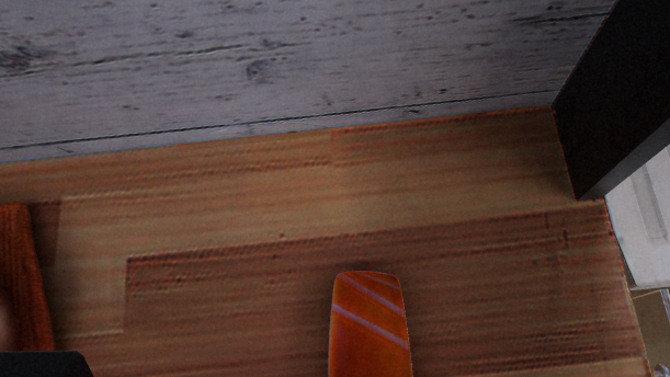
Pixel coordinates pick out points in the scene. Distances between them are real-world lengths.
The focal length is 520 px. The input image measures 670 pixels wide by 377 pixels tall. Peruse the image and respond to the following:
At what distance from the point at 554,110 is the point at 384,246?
0.324 feet

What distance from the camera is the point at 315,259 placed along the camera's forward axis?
0.22 m

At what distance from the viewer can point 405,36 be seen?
0.577 ft

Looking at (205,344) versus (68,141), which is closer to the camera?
(205,344)

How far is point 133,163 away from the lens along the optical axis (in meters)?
0.24

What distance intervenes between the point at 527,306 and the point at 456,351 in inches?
1.33

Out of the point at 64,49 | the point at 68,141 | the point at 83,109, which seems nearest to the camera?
the point at 64,49

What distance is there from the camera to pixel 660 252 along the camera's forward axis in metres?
0.21

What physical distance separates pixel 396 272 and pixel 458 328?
0.107ft

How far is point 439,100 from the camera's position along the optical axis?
0.22 m

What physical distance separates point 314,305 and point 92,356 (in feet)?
0.30

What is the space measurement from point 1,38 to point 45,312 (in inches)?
4.31

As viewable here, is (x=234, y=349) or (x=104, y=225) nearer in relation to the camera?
(x=234, y=349)

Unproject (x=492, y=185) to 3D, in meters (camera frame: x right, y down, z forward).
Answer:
(0.068, -0.001, 0.222)

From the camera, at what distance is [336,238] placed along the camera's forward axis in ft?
0.72

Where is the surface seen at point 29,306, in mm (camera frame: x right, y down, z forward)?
(-121, 47, 214)

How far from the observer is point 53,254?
229 mm

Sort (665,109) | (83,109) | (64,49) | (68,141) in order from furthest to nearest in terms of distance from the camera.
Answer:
(68,141), (83,109), (64,49), (665,109)

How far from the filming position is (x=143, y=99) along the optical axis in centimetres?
20.2

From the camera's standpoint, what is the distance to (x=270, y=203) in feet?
0.75

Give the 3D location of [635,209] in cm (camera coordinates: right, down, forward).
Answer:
(12.5, 0.9, 21.3)

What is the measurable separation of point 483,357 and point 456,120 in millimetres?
102

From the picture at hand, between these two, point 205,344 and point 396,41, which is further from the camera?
point 205,344
